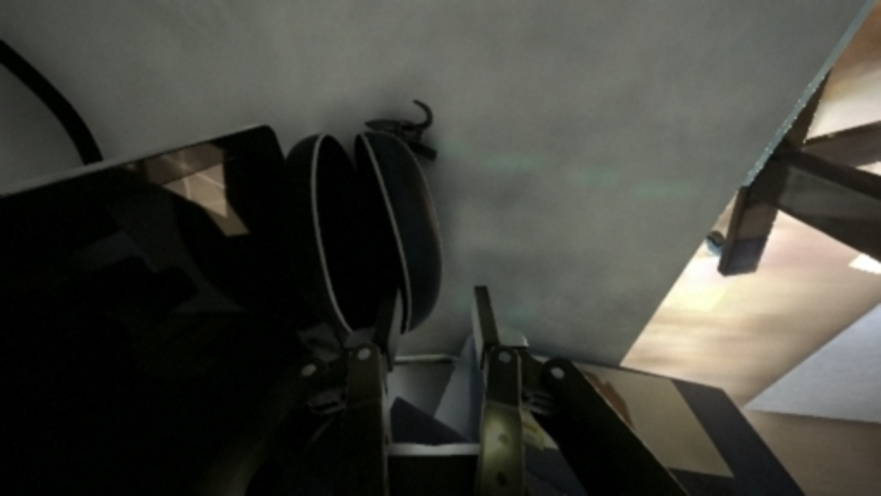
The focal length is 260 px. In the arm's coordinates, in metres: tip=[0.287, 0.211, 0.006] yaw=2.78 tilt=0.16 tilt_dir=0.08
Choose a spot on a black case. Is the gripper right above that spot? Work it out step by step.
Black case: pixel (339, 240)
Spot straight below the gripper: (450, 233)
Error right in the image ≈ -0.081 m
Error up in the image ≈ -0.001 m
Image right, in the arm's axes = (cos(yaw), sin(yaw)) = (cos(2.78), sin(2.78)) = (-0.935, 0.354)
Image up, in the arm's axes = (-sin(yaw), cos(yaw)) = (-0.354, -0.935)
Move = error right × image right + error up × image up = -0.081 × (-0.935, 0.354) + (-0.001) × (-0.354, -0.935) = (0.076, -0.028) m
New position = tip + move = (0.287, 0.211) + (0.076, -0.028) = (0.363, 0.183) m
Length of the move = √(0.076² + (-0.028)²) = 0.081 m
Lined up (within 0.02 m)? 0.081 ≥ 0.02, so no
